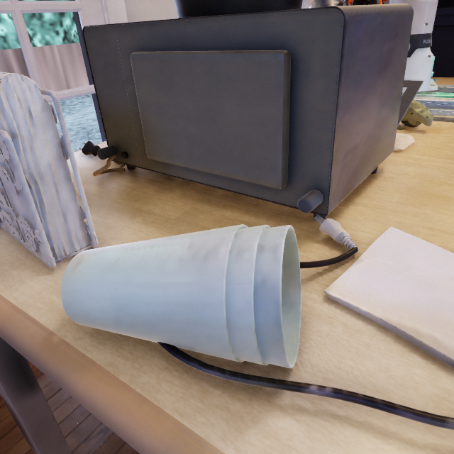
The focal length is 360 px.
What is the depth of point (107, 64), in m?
0.476
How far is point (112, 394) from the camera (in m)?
0.231
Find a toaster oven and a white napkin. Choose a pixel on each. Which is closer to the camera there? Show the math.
Toaster oven: at (228, 108), depth: about 36.9 cm
White napkin: at (403, 295), depth: about 28.1 cm
Compare the depths: 28.1 < 36.9
Answer: white napkin
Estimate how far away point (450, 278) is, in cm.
29.8
